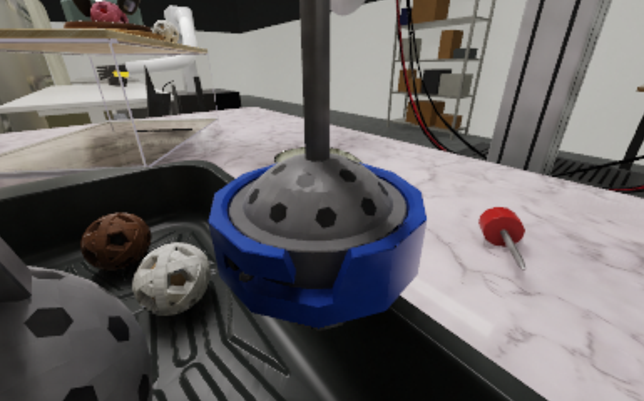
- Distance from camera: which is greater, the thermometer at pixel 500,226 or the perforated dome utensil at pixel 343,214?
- the thermometer
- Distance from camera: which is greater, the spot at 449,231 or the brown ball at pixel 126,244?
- the spot at 449,231
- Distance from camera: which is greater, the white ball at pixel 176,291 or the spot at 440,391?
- the white ball at pixel 176,291
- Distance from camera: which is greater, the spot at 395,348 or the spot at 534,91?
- the spot at 534,91
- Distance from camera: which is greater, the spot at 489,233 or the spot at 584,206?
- the spot at 584,206
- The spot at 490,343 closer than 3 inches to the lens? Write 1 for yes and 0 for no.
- 0
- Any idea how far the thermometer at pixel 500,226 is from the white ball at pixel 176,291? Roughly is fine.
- I get 10 inches.
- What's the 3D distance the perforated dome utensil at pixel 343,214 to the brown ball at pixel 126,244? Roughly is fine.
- Best guess: 8 inches.
